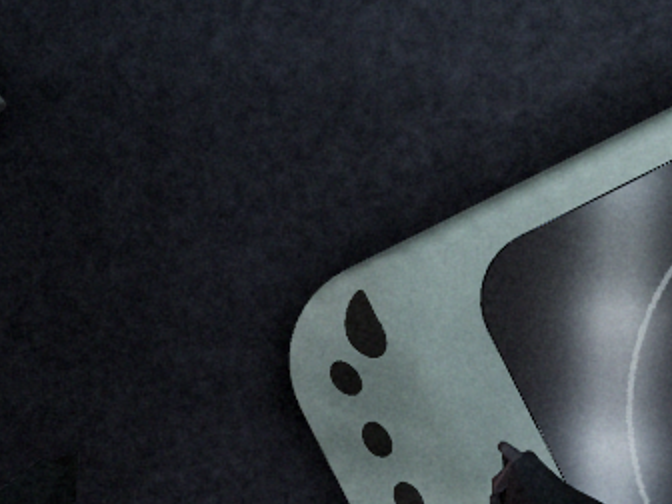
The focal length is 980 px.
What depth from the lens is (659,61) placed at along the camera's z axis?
0.224m

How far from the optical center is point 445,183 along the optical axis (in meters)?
0.226

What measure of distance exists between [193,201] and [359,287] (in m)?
0.051

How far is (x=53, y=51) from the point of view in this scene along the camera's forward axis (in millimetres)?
226

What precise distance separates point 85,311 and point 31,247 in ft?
0.065

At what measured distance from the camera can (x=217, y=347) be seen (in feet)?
0.750

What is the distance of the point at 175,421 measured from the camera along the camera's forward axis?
0.230 m

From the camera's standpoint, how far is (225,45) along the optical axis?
0.226 meters

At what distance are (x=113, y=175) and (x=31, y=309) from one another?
37 mm

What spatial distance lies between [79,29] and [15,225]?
0.049 meters

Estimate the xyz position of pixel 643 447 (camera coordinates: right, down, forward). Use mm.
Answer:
(60, 38, 194)

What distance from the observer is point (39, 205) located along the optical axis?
0.228 metres

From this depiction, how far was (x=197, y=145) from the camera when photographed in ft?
0.744

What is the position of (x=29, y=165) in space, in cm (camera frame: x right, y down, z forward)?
(-7.3, -2.1, 22.8)

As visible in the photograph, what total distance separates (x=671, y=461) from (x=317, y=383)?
7.1 cm

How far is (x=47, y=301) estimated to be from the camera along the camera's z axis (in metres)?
0.229

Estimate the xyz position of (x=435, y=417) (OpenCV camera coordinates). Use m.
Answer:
(0.020, 0.033, 0.197)

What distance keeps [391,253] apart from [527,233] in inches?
1.06
